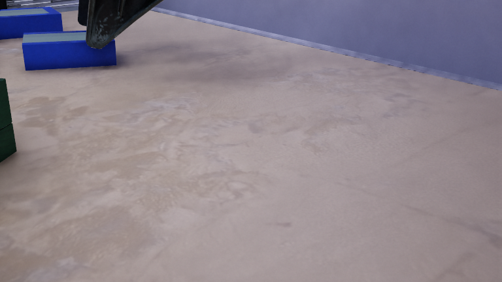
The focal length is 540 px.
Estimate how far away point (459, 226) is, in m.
0.242
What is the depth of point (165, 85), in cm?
41.8
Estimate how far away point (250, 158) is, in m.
0.300
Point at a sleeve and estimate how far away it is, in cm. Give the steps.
Pixel: (58, 57)
Opposite edges: (23, 51), (115, 46)
Size in pixels = sqrt((115 - 23)^2 + (51 - 46)^2) = 92 px
Physical size: about 7.3 cm
Distance from the camera = focal length * physical size / size in pixels = 540 * 7.3 / 92 = 42.8 cm
